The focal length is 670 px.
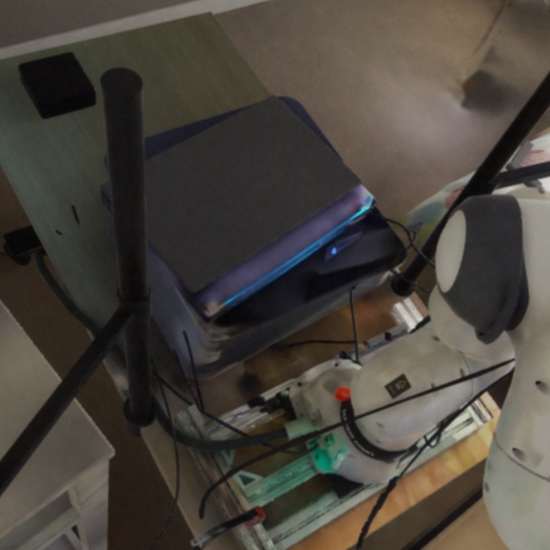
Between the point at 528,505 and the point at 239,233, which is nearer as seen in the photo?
the point at 528,505

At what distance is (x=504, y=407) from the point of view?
501 mm

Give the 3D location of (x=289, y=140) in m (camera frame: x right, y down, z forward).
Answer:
(0.025, -0.227, 1.146)

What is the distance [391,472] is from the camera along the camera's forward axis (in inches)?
43.50

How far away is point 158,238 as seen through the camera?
100.1 centimetres

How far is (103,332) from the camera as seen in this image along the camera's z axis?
812 millimetres

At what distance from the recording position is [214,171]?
3.554 feet

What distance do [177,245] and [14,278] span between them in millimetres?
1183

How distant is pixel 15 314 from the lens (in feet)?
6.38

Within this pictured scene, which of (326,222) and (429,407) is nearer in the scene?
(429,407)

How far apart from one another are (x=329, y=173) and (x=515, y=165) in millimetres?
1064

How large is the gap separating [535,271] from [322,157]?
2.255 feet

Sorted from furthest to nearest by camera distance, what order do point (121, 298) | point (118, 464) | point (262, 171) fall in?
point (118, 464), point (262, 171), point (121, 298)

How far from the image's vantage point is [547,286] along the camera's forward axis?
1.606ft

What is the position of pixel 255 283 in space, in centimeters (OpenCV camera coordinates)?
(-2.9, 1.2, 99.7)

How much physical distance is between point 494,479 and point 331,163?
0.73 metres

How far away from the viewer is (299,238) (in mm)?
1057
